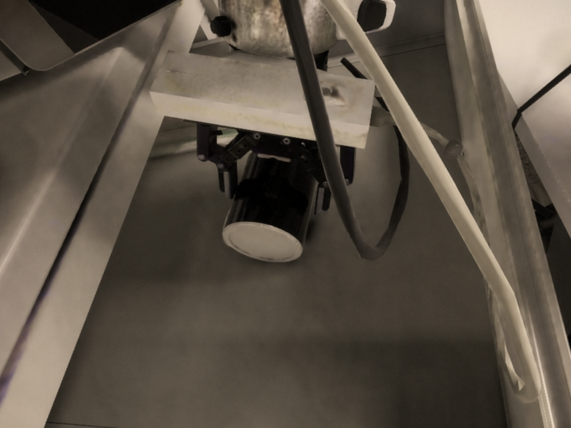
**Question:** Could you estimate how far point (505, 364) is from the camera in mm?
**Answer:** 162

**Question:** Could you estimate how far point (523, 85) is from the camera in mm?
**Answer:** 398

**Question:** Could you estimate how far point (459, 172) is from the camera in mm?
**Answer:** 422

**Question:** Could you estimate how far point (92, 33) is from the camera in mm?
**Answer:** 374

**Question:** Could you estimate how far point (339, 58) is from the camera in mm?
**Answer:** 592

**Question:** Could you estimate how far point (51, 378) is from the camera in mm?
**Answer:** 326

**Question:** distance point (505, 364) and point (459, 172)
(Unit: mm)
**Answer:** 295

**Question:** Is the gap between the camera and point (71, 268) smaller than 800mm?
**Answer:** yes

